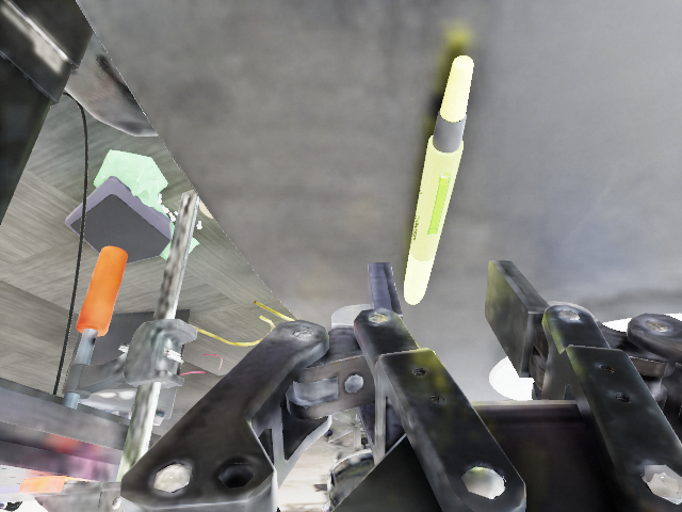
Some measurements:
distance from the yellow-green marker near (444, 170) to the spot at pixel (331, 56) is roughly 2.3 inches
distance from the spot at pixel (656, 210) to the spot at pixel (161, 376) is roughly 11.7 inches
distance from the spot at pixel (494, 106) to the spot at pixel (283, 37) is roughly 3.0 inches
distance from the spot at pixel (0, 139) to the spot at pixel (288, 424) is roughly 14.6 inches
